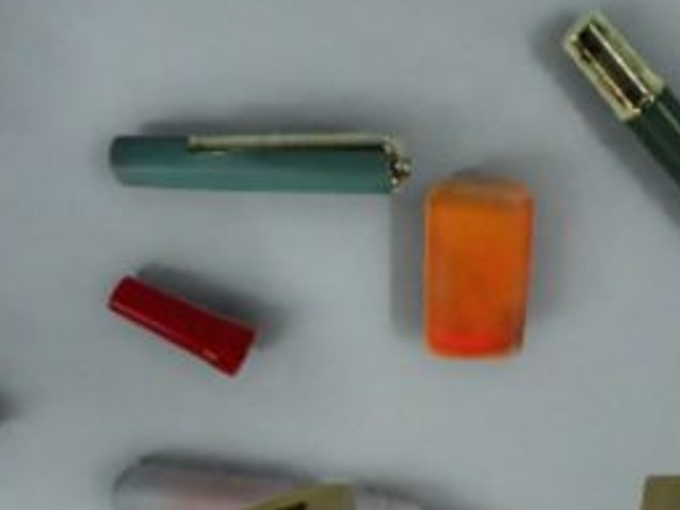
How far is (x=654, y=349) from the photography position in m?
0.15

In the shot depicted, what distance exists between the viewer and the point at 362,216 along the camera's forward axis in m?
0.15

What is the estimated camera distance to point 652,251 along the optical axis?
0.14m

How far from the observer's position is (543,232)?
0.466ft

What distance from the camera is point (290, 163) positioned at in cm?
13.4

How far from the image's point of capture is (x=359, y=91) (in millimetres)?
136

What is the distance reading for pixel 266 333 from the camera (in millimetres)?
170

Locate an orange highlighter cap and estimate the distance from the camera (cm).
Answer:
(492,213), 12.8 cm

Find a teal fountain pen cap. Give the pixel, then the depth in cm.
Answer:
(184, 158), 13.9 cm
